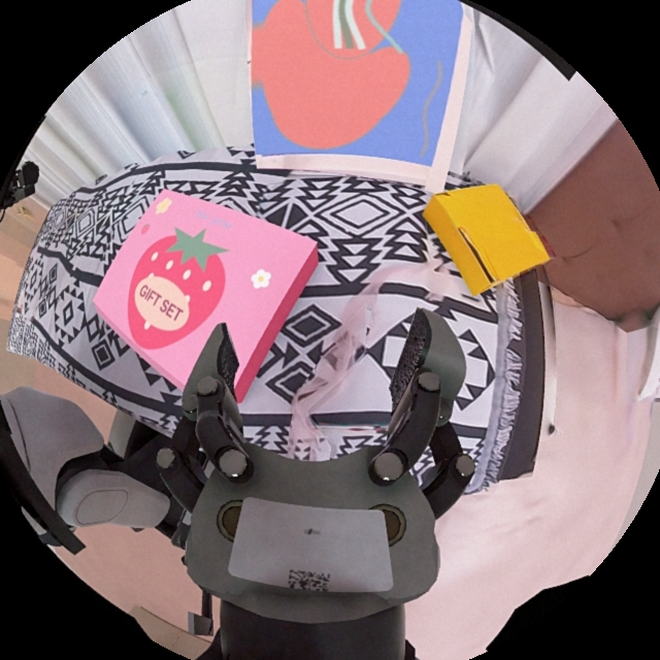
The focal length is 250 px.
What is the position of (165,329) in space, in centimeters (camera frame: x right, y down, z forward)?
(-21.4, -0.1, 27.2)

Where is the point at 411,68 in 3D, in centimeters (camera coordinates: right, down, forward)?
(12.9, -41.2, 21.4)

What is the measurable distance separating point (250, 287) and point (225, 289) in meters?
0.03

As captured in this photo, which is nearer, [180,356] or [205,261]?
[180,356]

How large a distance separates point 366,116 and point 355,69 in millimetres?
90

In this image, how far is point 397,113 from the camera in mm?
288

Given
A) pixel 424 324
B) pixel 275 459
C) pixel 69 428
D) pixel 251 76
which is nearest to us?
pixel 275 459

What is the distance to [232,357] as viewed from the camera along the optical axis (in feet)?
0.37

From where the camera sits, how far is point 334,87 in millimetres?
264

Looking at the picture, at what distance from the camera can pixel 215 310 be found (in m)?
0.28

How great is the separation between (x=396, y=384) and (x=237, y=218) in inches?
11.97

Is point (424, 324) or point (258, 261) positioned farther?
point (258, 261)

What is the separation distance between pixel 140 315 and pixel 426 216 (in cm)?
47.6

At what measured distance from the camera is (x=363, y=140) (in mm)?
339

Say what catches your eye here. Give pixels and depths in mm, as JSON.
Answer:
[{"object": "yellow cardboard box", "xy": [493, 249], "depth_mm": 305}, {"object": "pink gift box", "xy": [186, 266], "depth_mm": 289}]

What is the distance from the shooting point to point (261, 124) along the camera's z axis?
327mm

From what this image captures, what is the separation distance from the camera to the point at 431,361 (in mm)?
83

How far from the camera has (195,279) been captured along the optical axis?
0.28m
